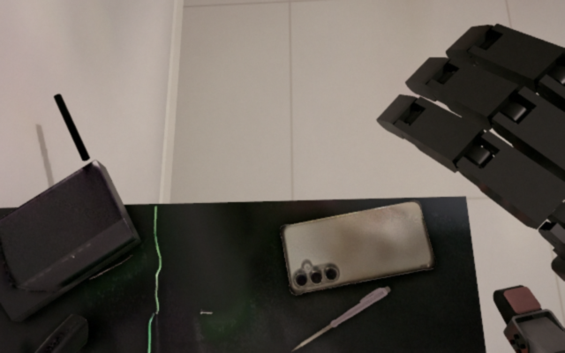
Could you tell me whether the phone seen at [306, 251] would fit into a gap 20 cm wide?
yes
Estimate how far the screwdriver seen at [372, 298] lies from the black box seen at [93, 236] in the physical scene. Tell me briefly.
They're about 33.6 cm apart.
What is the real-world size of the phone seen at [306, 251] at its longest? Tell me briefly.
Probably 17.1 cm.
